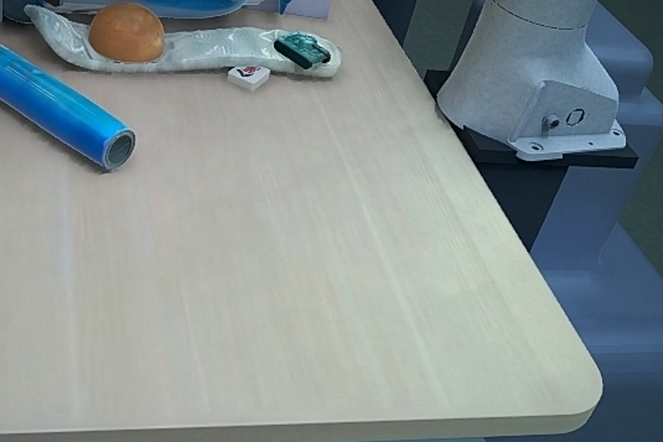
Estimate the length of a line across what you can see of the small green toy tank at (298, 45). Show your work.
Real span ~ 5.6 cm
Opposite edges: (283, 36), (323, 62)
Apparent span = sqrt((323 - 283)**2 + (62 - 36)**2) = 48 px
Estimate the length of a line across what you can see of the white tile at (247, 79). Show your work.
Real span ~ 4.7 cm
Opposite edges: (227, 79), (267, 79)
Apparent span = 267 - 227 = 40 px
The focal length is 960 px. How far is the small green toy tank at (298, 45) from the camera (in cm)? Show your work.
Depth = focal length * real span / apparent span = 960 * 5.6 / 48 = 112.0 cm
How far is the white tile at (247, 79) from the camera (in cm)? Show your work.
Depth = focal length * real span / apparent span = 960 * 4.7 / 40 = 112.8 cm
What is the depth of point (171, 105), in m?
1.006
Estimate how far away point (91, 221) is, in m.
0.828
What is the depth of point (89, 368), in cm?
69.4
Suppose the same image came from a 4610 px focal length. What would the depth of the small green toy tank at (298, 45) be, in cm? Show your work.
Depth = focal length * real span / apparent span = 4610 * 5.6 / 48 = 537.8 cm
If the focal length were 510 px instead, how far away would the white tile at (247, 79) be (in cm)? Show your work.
Depth = focal length * real span / apparent span = 510 * 4.7 / 40 = 59.9 cm
